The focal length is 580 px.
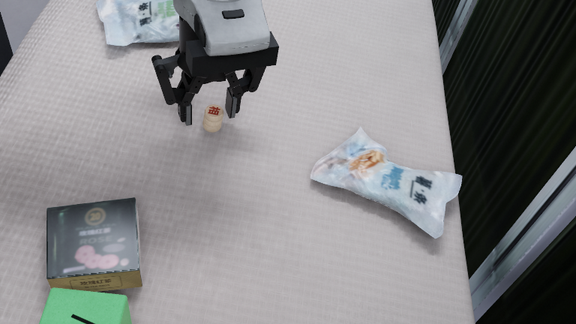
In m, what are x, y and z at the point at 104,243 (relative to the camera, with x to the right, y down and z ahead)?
(-0.188, 0.083, 0.592)

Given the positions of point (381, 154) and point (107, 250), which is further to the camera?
point (381, 154)

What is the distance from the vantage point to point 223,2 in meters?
0.562

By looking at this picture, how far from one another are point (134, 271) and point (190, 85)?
0.223 m

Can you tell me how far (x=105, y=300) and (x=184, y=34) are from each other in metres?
0.283

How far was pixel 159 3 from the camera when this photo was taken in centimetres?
86.7

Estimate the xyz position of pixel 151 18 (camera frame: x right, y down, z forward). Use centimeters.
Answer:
(-19.9, -21.0, 84.4)

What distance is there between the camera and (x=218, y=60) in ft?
1.877

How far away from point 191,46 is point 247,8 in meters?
0.066

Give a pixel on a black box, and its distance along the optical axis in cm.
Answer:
[88,238], 59.3 cm

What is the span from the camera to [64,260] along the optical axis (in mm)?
574

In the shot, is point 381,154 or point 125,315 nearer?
point 125,315

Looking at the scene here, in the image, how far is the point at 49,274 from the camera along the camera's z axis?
1.846 feet

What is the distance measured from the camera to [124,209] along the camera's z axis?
0.621 metres

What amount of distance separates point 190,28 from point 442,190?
14.21 inches

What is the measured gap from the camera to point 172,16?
84.8 cm

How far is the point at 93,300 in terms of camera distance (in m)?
0.519

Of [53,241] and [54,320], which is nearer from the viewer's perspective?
[54,320]
